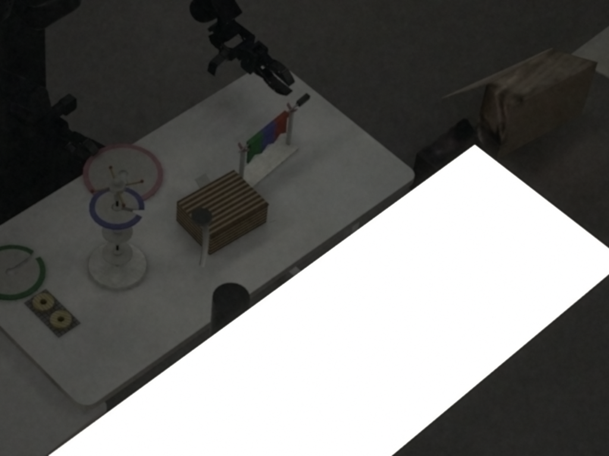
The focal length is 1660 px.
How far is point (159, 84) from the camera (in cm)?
586.9
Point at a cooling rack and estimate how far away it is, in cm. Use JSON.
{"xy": [57, 333], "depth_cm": 424.8}
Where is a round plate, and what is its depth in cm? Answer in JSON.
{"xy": [122, 220], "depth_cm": 418.4}
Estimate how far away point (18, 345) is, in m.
4.226
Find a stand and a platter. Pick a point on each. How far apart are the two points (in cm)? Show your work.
Stand: pixel (110, 266), depth ≈ 438.7 cm
Platter: pixel (9, 285), depth ≈ 432.6 cm
Offset across the image ≈ 26.1 cm
Depth offset = 438.7 - 432.6 = 6.1 cm
Straight-line distance = sqrt(offset across the image^2 + depth offset^2) = sqrt(26.1^2 + 6.1^2) = 26.8 cm
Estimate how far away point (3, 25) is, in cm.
456.4
